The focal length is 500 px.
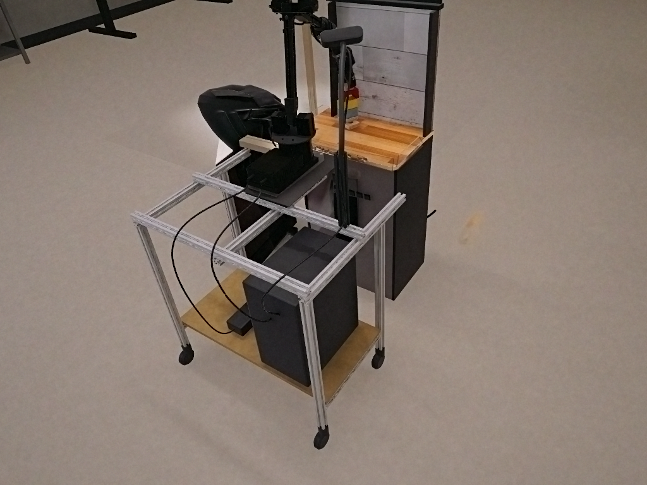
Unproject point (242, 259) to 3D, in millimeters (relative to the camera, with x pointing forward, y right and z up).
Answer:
(1063, -173, -37)

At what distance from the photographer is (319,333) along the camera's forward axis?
1217 millimetres

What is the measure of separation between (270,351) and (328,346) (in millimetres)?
149

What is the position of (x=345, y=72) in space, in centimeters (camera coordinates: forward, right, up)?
(149.7, 6.6, 51.5)

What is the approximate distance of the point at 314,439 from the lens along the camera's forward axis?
4.248ft

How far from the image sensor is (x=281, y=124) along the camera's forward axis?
125.0 cm

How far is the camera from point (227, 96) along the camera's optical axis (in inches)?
74.15

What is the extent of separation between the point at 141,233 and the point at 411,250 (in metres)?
0.885

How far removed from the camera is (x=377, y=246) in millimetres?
1229

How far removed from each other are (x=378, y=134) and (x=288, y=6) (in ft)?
1.703

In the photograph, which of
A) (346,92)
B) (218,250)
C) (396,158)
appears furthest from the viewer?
(346,92)

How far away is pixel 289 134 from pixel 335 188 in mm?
339

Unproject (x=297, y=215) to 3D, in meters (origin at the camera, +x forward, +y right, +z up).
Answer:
(1.191, -0.063, 0.065)

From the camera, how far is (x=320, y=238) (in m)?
1.258

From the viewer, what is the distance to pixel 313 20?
1251mm

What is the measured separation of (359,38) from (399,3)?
39.9 cm

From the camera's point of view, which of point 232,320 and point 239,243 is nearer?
point 239,243

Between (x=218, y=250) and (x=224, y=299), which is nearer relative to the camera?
(x=218, y=250)

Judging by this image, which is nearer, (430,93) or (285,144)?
(285,144)

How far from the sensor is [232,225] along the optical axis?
5.090ft

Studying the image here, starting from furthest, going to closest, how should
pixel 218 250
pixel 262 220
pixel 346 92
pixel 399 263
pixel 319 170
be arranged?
1. pixel 399 263
2. pixel 346 92
3. pixel 319 170
4. pixel 262 220
5. pixel 218 250

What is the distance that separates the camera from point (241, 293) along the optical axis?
155.7cm

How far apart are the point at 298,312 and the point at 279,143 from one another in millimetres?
430
